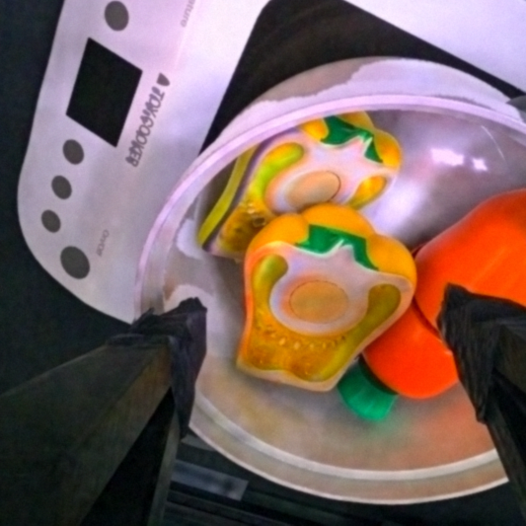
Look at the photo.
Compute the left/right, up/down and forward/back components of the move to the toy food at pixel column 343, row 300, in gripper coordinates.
In the gripper's frame, the offset from the fingertips to the toy food at pixel column 343, row 300 is 8 mm right, 13 mm down and 19 mm forward.
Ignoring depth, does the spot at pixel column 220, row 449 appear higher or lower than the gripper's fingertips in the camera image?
The spot at pixel column 220, row 449 is lower in the camera image.
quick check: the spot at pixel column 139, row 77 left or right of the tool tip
With the gripper as reference, the spot at pixel column 139, row 77 sits to the left.
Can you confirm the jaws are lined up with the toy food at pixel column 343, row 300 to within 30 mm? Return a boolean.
True
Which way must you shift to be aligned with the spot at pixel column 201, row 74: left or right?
Aligning the TCP with the spot at pixel column 201, row 74 requires a shift to the left.
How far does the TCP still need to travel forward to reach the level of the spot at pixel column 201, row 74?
Along where the gripper points, the separation between its tips and the spot at pixel column 201, row 74 is 63 mm.
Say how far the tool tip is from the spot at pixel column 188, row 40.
Straight-line range from the fingertips to the spot at pixel column 188, row 40: 85 mm.
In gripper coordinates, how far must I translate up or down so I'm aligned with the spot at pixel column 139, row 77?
The up/down offset of the spot at pixel column 139, row 77 from the tool axis, in the gripper's own frame, is 33 mm up.
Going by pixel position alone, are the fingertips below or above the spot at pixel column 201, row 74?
In the picture, the fingertips are below the spot at pixel column 201, row 74.
